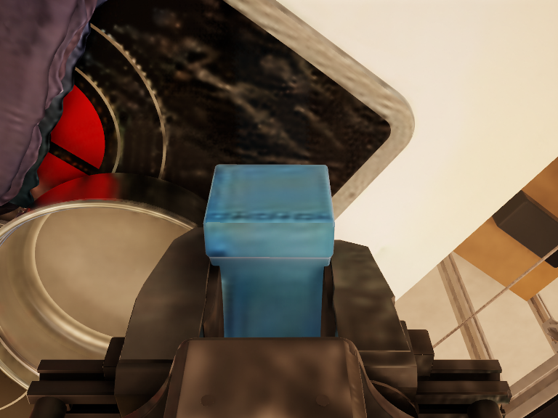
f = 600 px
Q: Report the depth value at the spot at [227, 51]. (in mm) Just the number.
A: 186
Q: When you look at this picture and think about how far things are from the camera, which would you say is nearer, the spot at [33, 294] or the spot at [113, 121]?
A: spot at [113, 121]
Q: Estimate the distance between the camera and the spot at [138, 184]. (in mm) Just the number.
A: 196
